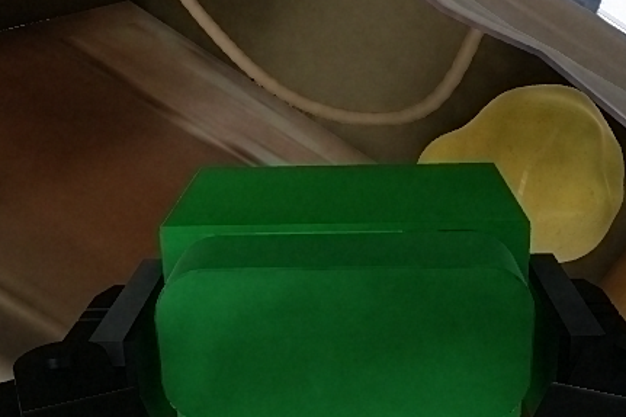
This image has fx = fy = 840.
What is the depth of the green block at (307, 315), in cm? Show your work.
Real size ≈ 5.7 cm
Edge pixels: (154, 317), (535, 313)
Size in the image = √((535 - 154)² + (317 - 313)²) = 381 px
Distance from the camera = focal length · real size / size in the image = 840 · 5.7 / 381 = 12.6 cm
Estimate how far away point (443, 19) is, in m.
0.41
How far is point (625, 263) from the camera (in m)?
0.39
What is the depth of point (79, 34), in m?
0.39
